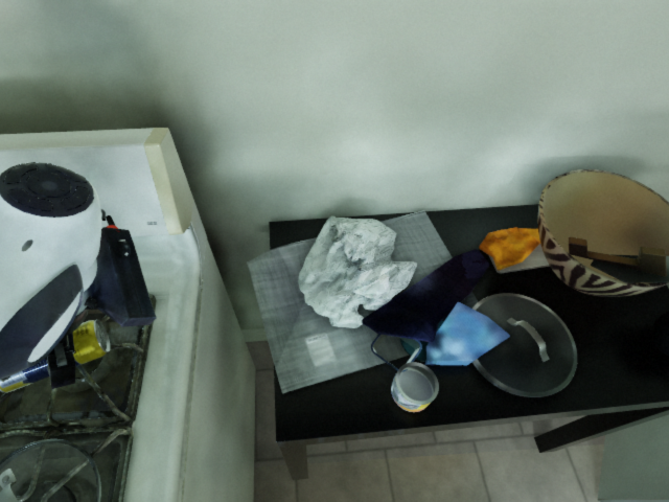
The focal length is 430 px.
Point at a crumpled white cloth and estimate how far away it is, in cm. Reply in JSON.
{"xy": [348, 273], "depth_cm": 89.2}
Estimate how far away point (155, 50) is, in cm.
68.5
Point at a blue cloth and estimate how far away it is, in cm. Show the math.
Pixel: (460, 334)
Edges: (451, 364), (485, 315)
Apparent span = √((485 - 451)² + (364 - 315)²) = 60 px
Real span ≈ 12.5 cm
Depth = focal length × real span / apparent span = 430 × 12.5 / 60 = 89.6 cm
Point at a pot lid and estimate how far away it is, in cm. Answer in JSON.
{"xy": [538, 361], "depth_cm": 82.7}
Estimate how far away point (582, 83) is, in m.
0.800
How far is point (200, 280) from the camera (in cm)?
77.1
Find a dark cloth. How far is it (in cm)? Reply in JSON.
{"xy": [433, 301], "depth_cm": 91.6}
